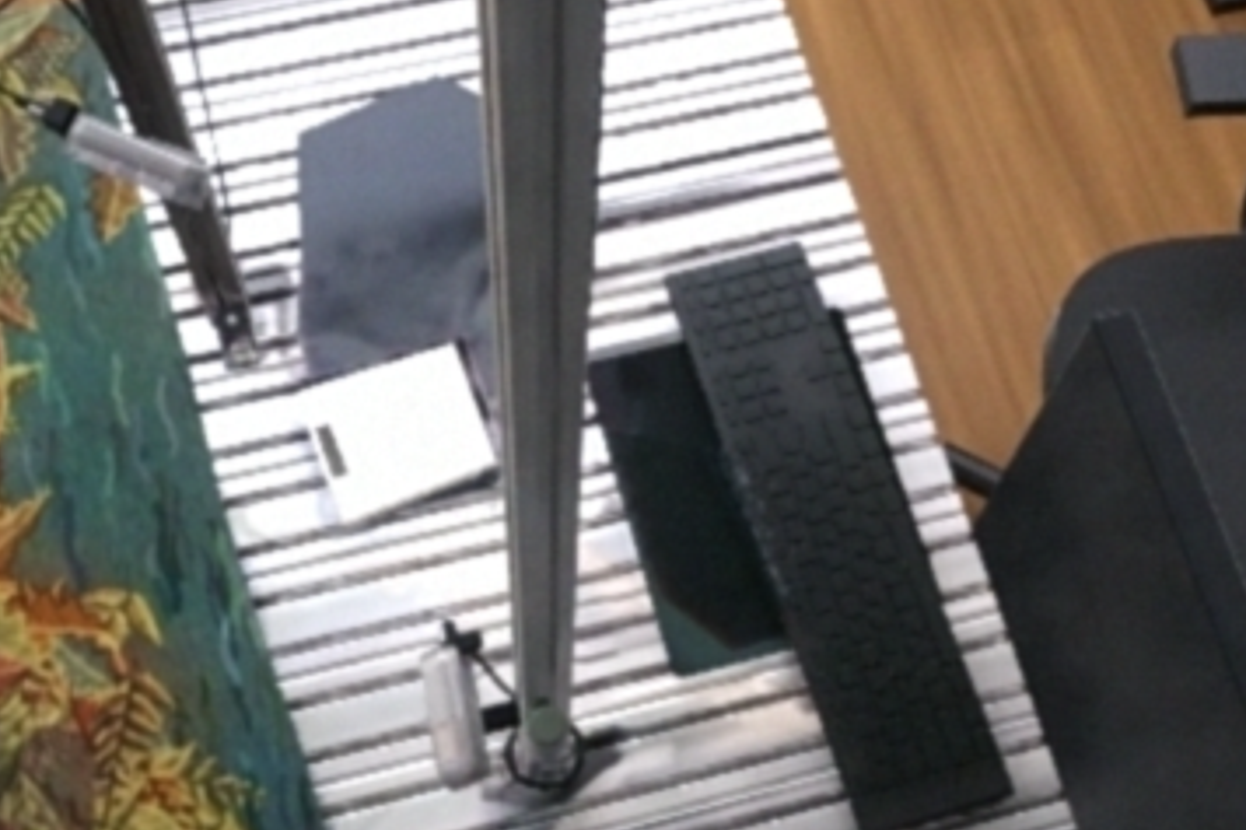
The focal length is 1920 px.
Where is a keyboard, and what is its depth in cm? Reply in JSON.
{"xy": [890, 691], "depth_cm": 136.5}
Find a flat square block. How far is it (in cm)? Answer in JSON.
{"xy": [393, 425], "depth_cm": 142.6}
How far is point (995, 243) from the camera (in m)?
2.403
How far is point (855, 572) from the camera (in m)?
1.396
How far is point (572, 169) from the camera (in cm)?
59.2
